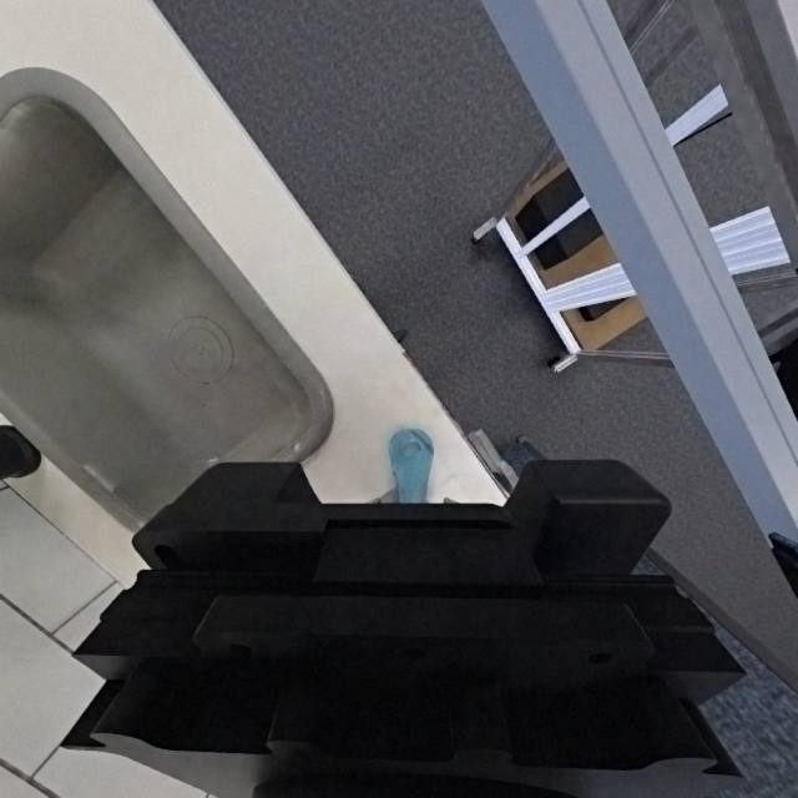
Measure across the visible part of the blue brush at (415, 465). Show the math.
Actual size ≈ 2.5 cm
Opposite edges: (391, 465), (431, 465)
Apparent size = 431 - 391 = 40 px
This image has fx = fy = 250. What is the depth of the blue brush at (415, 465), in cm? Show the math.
Depth = focal length * actual size / apparent size = 250 * 2.5 / 40 = 15.6 cm
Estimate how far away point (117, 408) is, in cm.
20.4
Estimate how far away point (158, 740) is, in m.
0.029
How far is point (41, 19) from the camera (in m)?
0.121
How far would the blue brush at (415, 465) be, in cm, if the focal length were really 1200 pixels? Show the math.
Depth = focal length * actual size / apparent size = 1200 * 2.5 / 40 = 75.0 cm
